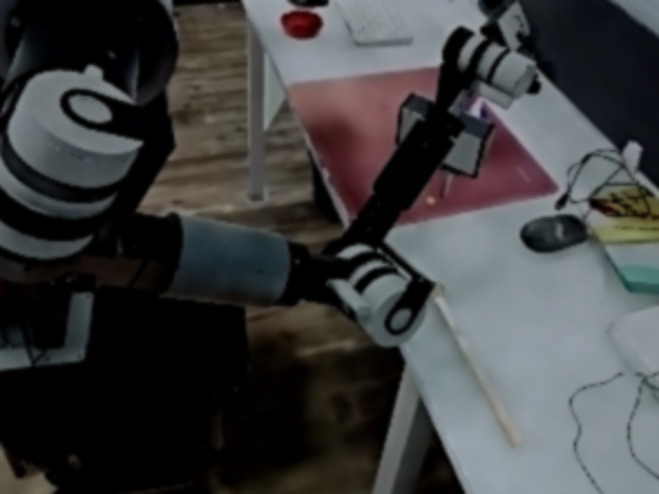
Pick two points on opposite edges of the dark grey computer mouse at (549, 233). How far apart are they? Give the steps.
Actual size: about 12.3 cm
Endpoints: (520, 233), (591, 233)
Size in pixels = 591 - 520 = 71 px
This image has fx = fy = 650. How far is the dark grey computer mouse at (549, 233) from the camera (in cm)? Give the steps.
Depth = focal length * actual size / size in pixels = 650 * 12.3 / 71 = 112.6 cm
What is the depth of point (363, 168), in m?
1.177
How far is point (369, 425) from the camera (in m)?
1.594
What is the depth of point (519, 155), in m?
1.262
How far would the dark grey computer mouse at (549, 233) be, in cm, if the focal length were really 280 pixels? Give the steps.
Depth = focal length * actual size / size in pixels = 280 * 12.3 / 71 = 48.5 cm
